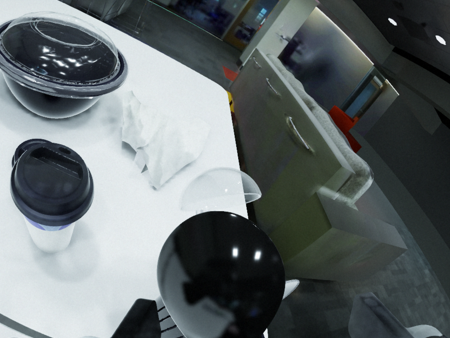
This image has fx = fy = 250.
> Would moving the gripper 7 cm in its pointing direction leave it still before the black bowl at pixel (48, 72)?
yes
> Give the straight-line distance between the white tissue and the tool tip.
36.4 cm
> Relative move from jaws to the clear spoon at pixel (244, 189)?
left by 0.4 cm; up by 4.5 cm; forward by 4.9 cm
> I need to center on the black bowl at pixel (48, 72). Shift left or right?
left
